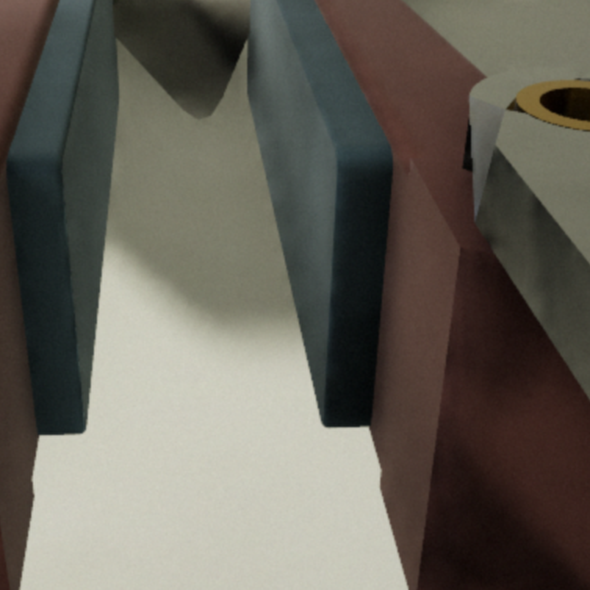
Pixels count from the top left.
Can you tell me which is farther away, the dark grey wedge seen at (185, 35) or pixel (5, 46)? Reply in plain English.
Between the dark grey wedge seen at (185, 35) and pixel (5, 46), the greater distance from the camera belongs to the dark grey wedge seen at (185, 35).
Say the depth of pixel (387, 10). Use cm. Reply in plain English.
The distance from the camera to pixel (387, 10) is 7.2 centimeters.
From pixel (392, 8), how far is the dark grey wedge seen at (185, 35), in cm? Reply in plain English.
The real-world distance between pixel (392, 8) and the dark grey wedge seen at (185, 35) is approximately 3.7 centimeters.
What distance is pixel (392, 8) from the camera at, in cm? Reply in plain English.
The range from the camera to pixel (392, 8) is 7.2 centimeters.
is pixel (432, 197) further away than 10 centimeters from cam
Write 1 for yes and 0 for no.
0
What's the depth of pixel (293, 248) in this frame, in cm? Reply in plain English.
From the viewpoint of this photo, pixel (293, 248) is 7.3 centimeters away.
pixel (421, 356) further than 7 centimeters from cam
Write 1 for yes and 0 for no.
0
